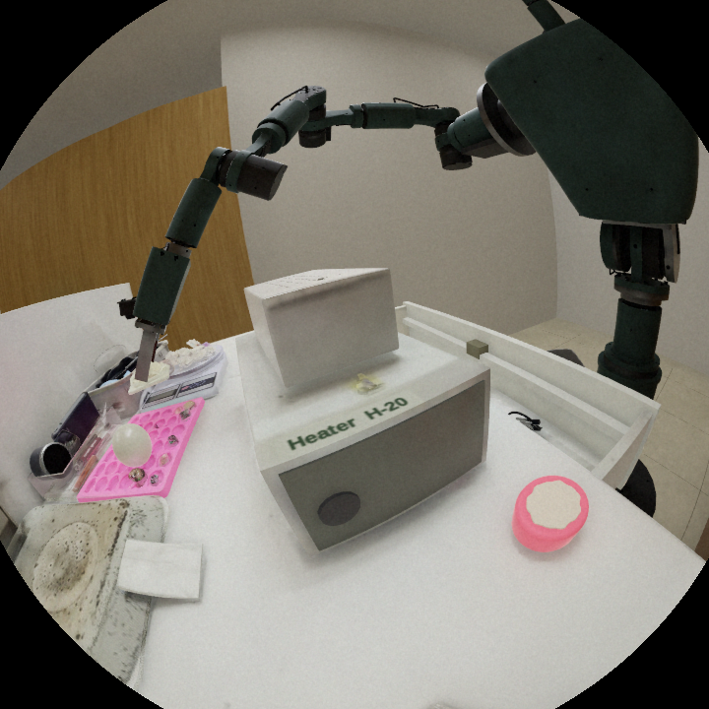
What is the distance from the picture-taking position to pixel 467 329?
1.757 ft

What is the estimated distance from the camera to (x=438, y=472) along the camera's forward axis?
0.16 metres

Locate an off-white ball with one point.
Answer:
(131,447)

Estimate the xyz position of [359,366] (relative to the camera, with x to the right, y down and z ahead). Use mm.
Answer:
(4, 9, 193)

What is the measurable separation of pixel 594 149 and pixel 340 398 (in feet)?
1.51

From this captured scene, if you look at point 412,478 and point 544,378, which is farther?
point 544,378

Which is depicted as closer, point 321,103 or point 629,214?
point 629,214

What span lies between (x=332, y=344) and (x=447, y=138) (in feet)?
2.02

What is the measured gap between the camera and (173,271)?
23.2 centimetres

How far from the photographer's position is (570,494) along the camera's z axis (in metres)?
0.11

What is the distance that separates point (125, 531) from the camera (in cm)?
12.8

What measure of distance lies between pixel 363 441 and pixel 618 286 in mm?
540

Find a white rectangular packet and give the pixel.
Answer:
[137,568]

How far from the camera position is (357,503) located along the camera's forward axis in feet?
0.44

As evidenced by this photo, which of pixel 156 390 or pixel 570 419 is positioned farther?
pixel 156 390

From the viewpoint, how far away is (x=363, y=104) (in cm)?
42.7

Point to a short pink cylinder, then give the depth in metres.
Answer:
(540, 544), 0.099 metres

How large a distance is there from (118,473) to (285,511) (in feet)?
0.81

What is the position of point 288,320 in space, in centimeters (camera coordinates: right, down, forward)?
(-3.8, -1.9, 15.6)

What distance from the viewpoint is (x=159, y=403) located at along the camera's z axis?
0.35m
